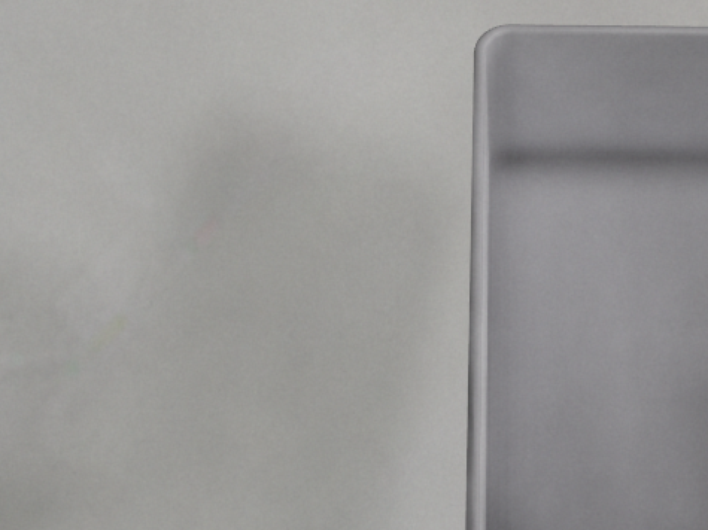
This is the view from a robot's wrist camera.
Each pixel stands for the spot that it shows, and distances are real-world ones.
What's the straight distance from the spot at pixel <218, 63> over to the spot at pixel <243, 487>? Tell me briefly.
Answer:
0.142 metres or so.
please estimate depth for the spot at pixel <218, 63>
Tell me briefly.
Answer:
It's about 0.312 metres away.
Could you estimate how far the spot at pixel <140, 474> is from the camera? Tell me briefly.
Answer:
Estimated at 0.306 metres.
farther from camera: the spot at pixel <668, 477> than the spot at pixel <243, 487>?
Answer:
No.
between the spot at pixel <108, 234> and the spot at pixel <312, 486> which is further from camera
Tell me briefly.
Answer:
The spot at pixel <312, 486> is the more distant one.
